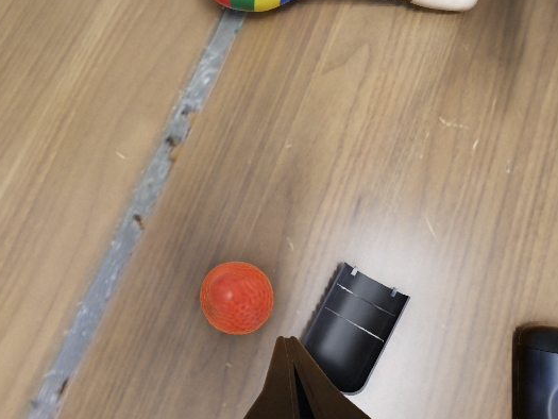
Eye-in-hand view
Input: Please tell me the depth of the battery cover near (x=348, y=323) as seen from the camera. Report lengths in cm.
Output: ~22.1 cm
Input: From the camera, how far is the spot at (x=424, y=330)? Report lengths in cm.
Output: ~22.1 cm
Input: Depth estimate for the spot at (x=435, y=242), please. Report lengths in cm.
Output: ~23.2 cm
Input: Can you tell how far the spot at (x=419, y=261) is from the camera? Report lengths in cm.
Output: ~23.0 cm
Input: Kindly provide the distance between the spot at (x=435, y=242) and the spot at (x=234, y=156). Report lengths in cm.
Output: ~14.1 cm
Input: The spot at (x=519, y=120) and the spot at (x=172, y=401): which of them is farther from the lens?
Output: The spot at (x=519, y=120)
Input: Depth reading at the spot at (x=482, y=341)? Report lengths in cm.
Output: ~21.9 cm
